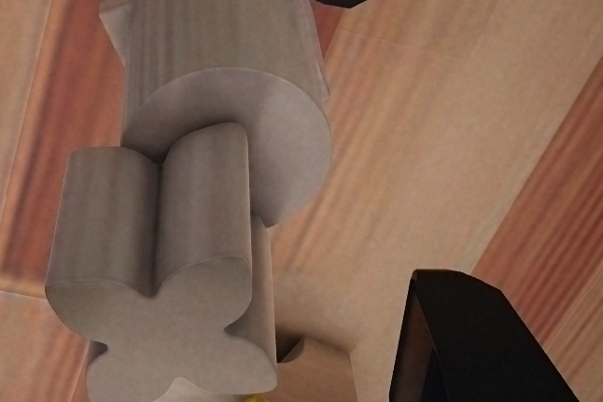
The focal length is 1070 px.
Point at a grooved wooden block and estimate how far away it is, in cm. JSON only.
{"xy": [202, 261], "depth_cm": 12.1}
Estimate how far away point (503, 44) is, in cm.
23.7
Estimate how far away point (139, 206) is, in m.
0.135
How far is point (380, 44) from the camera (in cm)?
23.8
